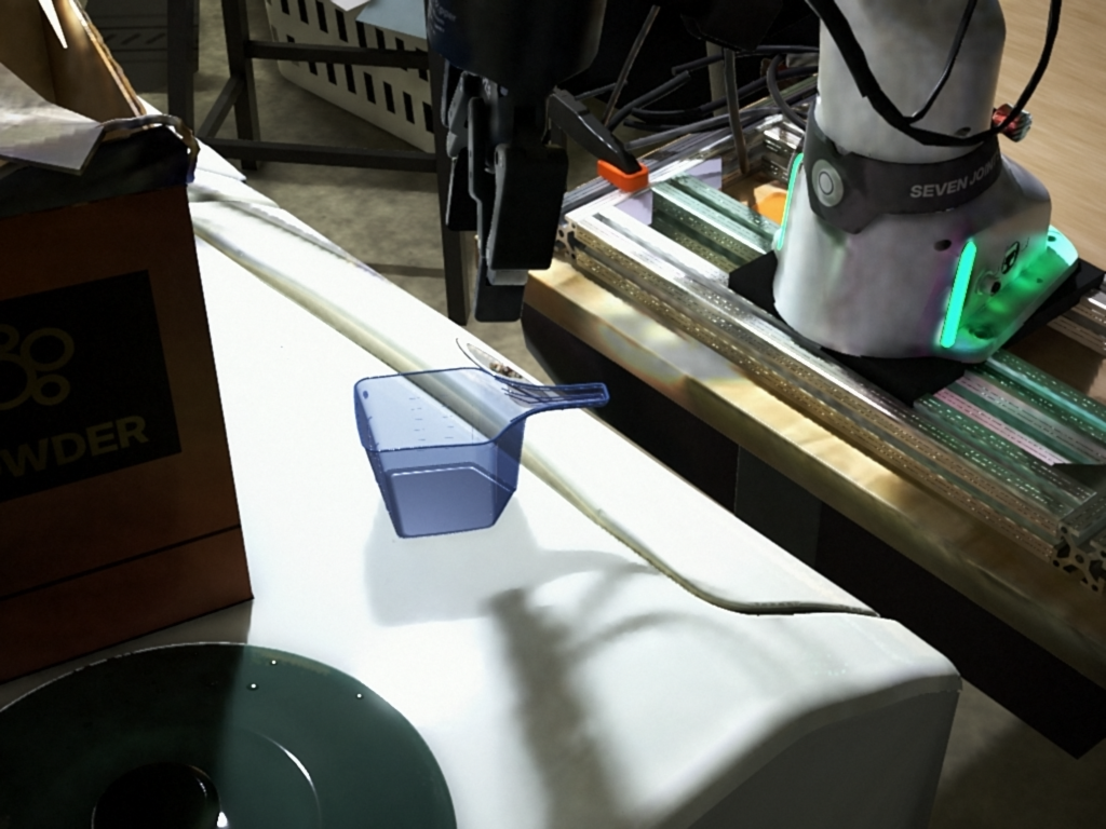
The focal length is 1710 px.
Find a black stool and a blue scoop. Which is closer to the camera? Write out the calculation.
Black stool: at (179, 95), depth ≈ 245.4 cm
Blue scoop: at (446, 434), depth ≈ 91.6 cm
Comparison: 91.6 < 245.4
Closer to the camera: blue scoop
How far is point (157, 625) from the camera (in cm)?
83.2
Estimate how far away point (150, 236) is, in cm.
70.8
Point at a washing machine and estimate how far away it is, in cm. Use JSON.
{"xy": [671, 526], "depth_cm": 94.0}
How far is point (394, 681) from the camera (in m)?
0.811
